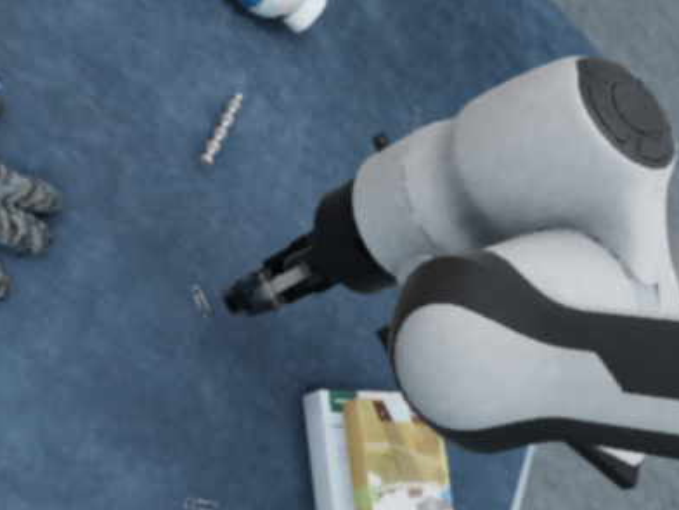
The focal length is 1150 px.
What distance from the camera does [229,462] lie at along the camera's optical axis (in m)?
0.858

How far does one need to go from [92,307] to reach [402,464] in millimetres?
275

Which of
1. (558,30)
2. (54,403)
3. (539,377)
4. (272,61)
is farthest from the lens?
(558,30)

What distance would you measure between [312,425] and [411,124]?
344mm

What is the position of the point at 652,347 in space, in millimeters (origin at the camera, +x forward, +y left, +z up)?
(497, -135, -40)

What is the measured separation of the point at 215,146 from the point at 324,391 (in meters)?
0.215

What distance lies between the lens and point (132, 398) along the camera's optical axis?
0.822 metres

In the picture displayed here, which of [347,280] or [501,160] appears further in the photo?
[347,280]

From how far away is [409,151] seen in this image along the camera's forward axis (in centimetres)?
66.4

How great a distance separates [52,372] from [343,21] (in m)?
0.476

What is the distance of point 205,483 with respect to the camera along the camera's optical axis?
83.9 centimetres

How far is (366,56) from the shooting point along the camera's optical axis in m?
1.101

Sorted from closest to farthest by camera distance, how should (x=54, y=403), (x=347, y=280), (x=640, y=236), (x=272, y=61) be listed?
(x=640, y=236), (x=347, y=280), (x=54, y=403), (x=272, y=61)

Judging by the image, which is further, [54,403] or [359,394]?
[359,394]

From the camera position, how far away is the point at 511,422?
21.37 inches

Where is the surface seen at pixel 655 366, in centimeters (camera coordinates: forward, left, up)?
(49.6, -13.6, -4.8)

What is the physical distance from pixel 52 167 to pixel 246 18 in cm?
26.0

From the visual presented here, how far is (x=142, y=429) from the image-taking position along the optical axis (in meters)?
0.819

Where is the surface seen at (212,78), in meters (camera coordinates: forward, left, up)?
(0.965, 0.107, 0.147)

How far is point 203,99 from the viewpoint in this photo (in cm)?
95.2

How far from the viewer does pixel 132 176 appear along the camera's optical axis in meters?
0.881

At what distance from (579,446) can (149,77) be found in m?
0.538
